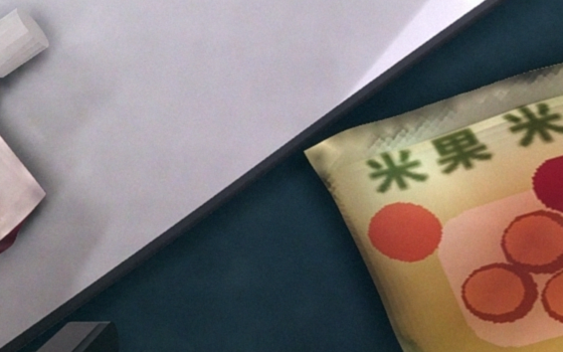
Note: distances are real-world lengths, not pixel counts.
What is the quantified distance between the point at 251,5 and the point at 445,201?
0.239 feet

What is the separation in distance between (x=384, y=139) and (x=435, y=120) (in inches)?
0.56

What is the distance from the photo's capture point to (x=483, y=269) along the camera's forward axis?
157 millimetres

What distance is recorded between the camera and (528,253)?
6.09 inches

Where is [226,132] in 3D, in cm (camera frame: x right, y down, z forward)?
(-1.5, -1.2, 17.9)

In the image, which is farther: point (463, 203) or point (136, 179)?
point (136, 179)

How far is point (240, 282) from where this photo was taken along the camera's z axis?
0.189 metres

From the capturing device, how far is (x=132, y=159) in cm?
18.1

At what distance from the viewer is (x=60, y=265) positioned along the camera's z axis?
0.185m

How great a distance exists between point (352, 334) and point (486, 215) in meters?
0.056

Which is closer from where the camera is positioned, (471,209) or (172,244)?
(471,209)

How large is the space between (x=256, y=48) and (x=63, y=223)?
0.237ft

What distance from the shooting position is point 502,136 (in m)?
0.163

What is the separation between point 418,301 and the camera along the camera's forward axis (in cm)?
16.5

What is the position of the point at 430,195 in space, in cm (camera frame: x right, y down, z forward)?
(3.7, 0.5, 16.2)

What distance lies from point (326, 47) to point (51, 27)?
0.074m

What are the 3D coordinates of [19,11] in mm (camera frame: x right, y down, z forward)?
(-65, -41, 164)

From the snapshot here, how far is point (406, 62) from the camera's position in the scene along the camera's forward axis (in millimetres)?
175

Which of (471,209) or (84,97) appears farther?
(84,97)

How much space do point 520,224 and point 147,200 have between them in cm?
9.9

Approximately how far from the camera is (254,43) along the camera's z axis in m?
0.176
